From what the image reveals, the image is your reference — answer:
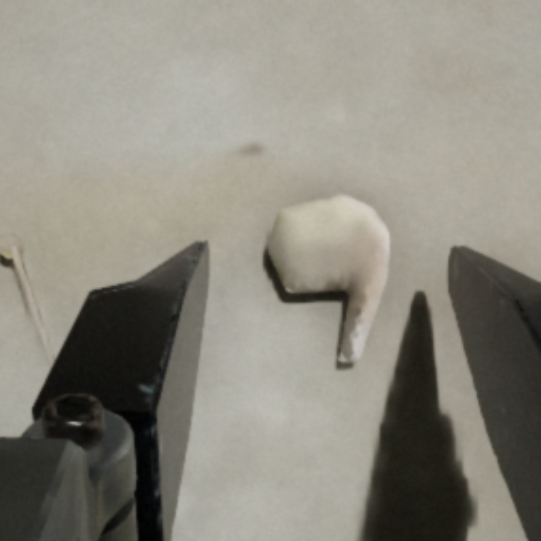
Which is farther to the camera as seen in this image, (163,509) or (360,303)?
(360,303)

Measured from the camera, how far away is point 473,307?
116 millimetres

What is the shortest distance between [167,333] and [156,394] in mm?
12

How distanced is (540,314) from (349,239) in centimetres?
4.8

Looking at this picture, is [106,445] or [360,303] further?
[360,303]

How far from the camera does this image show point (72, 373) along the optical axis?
81 mm

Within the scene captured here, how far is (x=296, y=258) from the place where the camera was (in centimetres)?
13.9

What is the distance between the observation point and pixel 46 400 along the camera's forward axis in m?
0.077

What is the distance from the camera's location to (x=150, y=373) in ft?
0.267

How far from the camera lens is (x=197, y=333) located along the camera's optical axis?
115 mm

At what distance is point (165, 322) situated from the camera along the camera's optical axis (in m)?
0.092

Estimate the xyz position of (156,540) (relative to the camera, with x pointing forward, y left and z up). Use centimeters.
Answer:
(8.2, 1.2, -2.8)

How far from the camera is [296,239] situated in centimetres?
13.9

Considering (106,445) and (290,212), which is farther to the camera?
(290,212)

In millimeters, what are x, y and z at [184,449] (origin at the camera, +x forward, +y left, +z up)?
(100, 11, -23)
